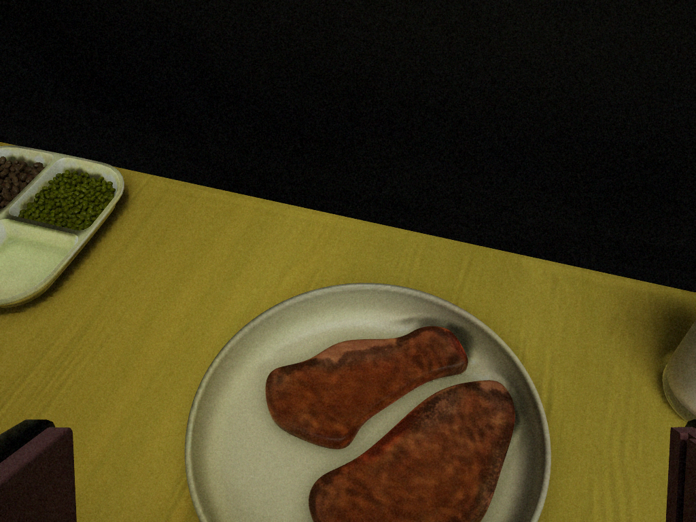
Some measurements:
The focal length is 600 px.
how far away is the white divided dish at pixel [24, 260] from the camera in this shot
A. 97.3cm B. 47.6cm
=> B. 47.6cm
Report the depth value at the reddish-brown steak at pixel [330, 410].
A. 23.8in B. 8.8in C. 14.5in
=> C. 14.5in
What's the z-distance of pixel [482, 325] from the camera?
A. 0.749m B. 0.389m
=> B. 0.389m
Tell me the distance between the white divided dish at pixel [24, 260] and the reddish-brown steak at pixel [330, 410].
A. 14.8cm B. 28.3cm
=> B. 28.3cm
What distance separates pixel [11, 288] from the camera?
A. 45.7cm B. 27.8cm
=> A. 45.7cm
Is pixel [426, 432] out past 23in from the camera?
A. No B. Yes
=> A. No
